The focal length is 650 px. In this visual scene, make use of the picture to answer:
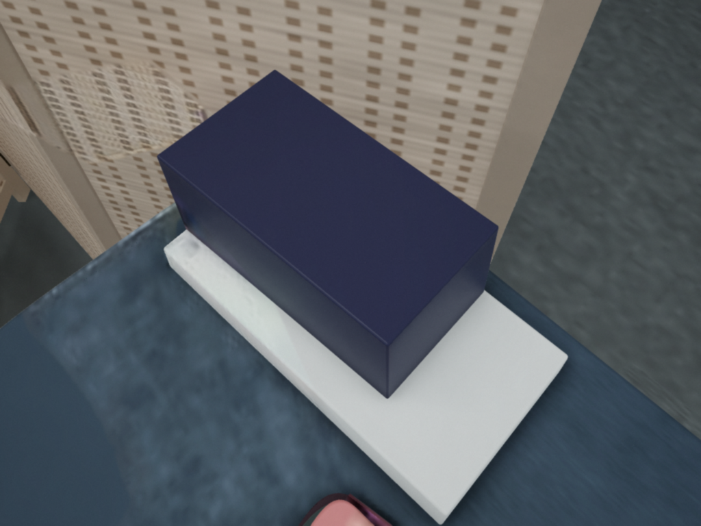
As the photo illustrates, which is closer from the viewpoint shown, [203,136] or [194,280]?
[203,136]

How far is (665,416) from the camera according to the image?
17.13 inches

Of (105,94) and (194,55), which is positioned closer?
(194,55)

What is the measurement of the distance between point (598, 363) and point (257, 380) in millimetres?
237

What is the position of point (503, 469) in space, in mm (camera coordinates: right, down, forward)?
(98, 132, 414)

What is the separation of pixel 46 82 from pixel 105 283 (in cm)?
25.7

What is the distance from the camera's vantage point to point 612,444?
0.424 meters

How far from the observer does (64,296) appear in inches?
18.22

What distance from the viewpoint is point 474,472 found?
389 mm

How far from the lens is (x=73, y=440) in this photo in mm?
414

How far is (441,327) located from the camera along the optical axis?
1.355ft

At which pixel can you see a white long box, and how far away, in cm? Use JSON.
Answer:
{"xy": [422, 433], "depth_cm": 40.0}

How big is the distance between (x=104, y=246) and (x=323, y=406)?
0.587 m

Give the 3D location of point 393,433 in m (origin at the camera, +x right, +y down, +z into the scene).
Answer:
(0.027, 0.105, 0.399)

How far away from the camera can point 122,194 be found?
760 millimetres

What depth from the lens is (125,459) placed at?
0.409m

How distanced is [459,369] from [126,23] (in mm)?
373
